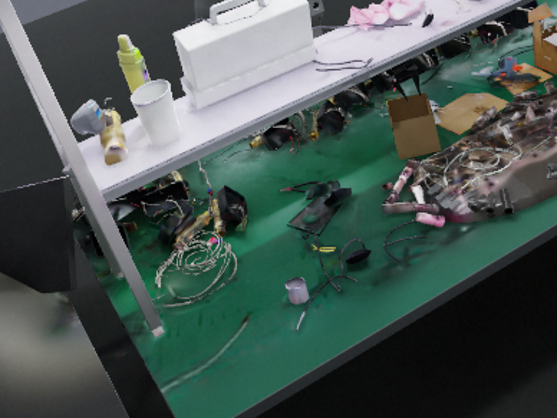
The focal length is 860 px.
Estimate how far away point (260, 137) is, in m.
3.081
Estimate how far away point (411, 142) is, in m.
2.831
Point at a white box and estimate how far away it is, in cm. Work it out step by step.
Location: (217, 58)
Opposite edges: (182, 68), (309, 14)
Apparent size = √((309 − 182)² + (68 − 14)²) = 138 px
Real size ≈ 39.3 cm
Depth = focal length × real size ÷ apparent size = 860 × 39.3 ÷ 138 = 244.9 cm
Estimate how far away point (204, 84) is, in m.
2.399
